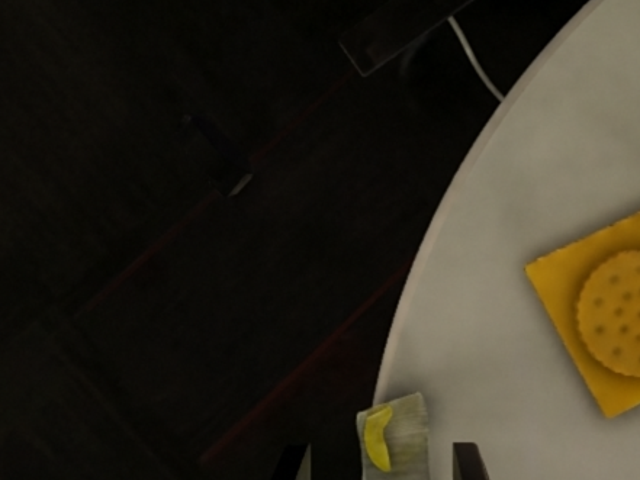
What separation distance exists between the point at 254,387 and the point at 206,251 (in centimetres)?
24.1

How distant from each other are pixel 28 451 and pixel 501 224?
1.063m

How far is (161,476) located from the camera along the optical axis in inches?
40.06

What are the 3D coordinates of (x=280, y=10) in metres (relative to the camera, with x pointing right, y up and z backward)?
(-0.064, 0.389, -0.943)

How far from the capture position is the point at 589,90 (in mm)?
202

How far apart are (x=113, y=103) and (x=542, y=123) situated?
3.017 ft

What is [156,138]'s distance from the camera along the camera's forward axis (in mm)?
989

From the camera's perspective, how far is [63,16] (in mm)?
1002

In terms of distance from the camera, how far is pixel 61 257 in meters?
1.025

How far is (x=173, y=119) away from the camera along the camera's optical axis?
3.222 ft

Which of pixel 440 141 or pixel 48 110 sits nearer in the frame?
pixel 440 141

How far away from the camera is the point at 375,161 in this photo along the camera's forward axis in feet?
3.059

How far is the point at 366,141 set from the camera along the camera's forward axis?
0.933 m

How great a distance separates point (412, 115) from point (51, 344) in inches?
28.24

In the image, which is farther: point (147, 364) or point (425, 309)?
point (147, 364)

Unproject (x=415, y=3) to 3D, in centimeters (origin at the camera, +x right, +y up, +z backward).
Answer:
(14.7, 36.1, -82.3)
